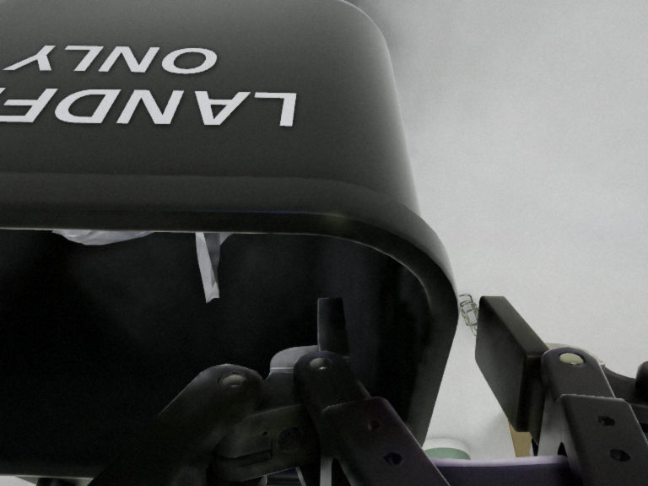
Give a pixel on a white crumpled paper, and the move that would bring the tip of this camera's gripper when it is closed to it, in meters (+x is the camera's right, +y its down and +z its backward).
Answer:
(207, 267), offset (-0.073, -0.015, -0.061)

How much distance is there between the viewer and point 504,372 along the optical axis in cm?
14.8

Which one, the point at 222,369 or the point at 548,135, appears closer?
the point at 222,369

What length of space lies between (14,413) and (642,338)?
15.26 inches

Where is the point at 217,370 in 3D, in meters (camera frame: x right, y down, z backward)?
(-0.022, 0.027, -0.121)

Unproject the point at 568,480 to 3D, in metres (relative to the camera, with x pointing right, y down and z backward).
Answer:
(0.039, 0.038, -0.093)

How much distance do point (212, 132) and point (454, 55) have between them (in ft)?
0.52

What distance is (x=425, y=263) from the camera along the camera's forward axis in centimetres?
11.9

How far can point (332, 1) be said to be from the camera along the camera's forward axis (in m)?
0.23

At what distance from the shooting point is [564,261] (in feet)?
1.16

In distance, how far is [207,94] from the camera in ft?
0.51

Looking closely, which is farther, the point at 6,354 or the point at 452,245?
the point at 452,245

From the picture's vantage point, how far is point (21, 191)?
114mm

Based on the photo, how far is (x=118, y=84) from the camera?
0.523ft

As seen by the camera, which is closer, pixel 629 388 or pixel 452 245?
pixel 629 388

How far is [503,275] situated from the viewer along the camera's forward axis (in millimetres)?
363

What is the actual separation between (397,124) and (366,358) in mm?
89

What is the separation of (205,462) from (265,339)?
131 millimetres
